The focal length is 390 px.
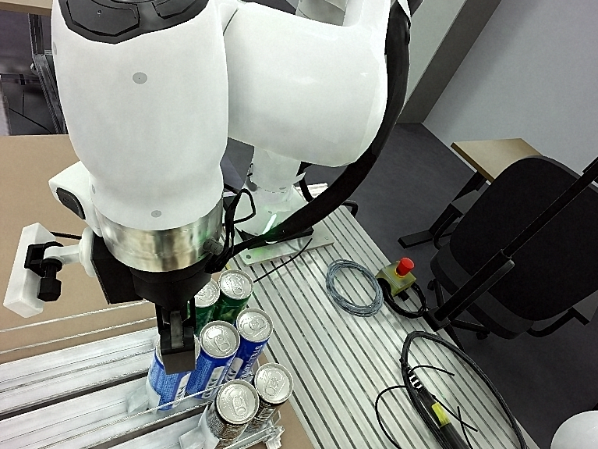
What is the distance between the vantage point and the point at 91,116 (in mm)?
189

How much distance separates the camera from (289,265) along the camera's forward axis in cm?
100.9

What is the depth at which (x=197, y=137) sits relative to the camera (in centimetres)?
21.1

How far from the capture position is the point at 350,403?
2.638ft

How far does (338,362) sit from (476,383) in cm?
36.7

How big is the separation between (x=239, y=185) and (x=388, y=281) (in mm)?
1507

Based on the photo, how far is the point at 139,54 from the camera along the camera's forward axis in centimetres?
17.2

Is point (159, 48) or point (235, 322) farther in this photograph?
point (235, 322)

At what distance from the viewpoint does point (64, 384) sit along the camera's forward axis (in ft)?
1.71

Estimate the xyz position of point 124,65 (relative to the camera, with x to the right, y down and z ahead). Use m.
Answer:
(-0.077, -0.070, 0.173)

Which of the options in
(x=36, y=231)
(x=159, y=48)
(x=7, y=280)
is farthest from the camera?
(x=7, y=280)

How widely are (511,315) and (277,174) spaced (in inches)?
50.64

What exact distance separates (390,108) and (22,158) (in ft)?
2.48

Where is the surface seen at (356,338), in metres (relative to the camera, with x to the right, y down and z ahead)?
(0.136, 0.267, 0.922)

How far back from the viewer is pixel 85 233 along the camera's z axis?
0.30m

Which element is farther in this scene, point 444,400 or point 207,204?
point 444,400

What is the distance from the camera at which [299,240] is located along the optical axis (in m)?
1.07

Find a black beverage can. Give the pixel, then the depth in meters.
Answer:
(239, 403), 0.469 meters
